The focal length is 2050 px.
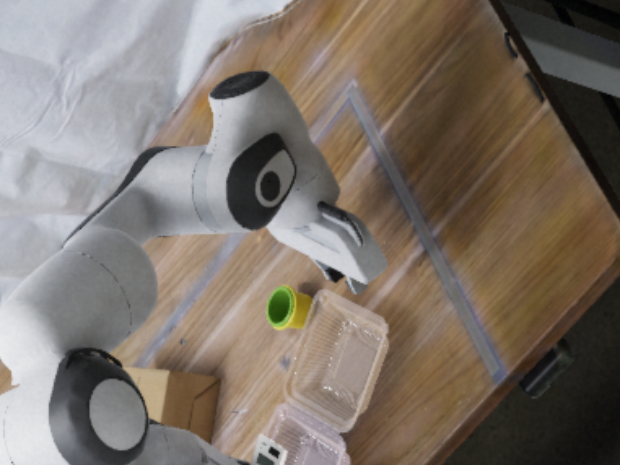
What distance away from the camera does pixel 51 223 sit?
9.659ft

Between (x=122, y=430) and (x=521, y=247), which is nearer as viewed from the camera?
(x=122, y=430)

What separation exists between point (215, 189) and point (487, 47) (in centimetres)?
39.4

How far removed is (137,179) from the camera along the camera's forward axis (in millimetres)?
2218

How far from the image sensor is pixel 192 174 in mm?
2181

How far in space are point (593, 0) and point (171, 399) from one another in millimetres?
1269

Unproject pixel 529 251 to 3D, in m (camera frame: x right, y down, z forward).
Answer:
(0.238, 0.020, 2.234)

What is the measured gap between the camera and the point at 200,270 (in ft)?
8.86

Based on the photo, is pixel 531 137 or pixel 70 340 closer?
pixel 70 340

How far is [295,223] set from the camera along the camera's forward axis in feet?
7.46

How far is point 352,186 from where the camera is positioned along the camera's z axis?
8.173 ft

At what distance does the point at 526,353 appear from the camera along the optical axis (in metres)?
2.21

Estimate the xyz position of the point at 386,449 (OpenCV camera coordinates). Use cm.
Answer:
(8.8, 24.9, 234.9)

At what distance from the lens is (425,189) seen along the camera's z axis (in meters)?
2.39

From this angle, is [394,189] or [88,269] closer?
[88,269]

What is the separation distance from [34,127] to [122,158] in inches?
6.36

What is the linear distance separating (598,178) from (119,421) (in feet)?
2.04
